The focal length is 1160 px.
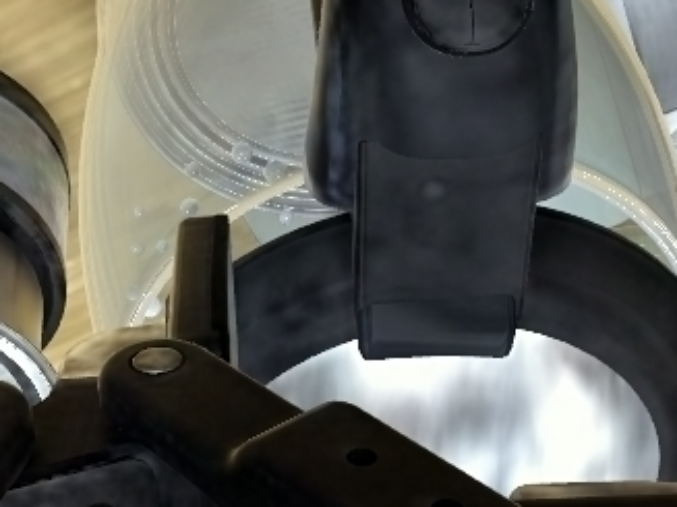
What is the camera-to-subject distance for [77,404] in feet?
0.39

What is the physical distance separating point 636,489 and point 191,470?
0.04 meters

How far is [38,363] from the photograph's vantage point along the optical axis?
35.9 cm

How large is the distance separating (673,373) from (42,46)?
28.5 centimetres

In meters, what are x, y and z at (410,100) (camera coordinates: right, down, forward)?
(0.011, -0.024, 0.179)

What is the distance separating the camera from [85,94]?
444 millimetres

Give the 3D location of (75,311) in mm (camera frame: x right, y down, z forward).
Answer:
(-121, 27, 527)

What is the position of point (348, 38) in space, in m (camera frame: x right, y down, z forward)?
(0.002, -0.033, 0.176)

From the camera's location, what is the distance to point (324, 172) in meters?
0.19

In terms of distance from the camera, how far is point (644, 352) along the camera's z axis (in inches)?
8.63

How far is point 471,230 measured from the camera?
0.644 feet

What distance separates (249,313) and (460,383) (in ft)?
0.13

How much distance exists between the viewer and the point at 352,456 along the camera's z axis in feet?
0.31

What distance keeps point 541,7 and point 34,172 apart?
276 millimetres

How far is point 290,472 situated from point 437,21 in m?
0.10

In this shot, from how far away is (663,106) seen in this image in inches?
18.46

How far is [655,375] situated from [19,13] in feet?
0.93

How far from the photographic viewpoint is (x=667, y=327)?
0.22 meters
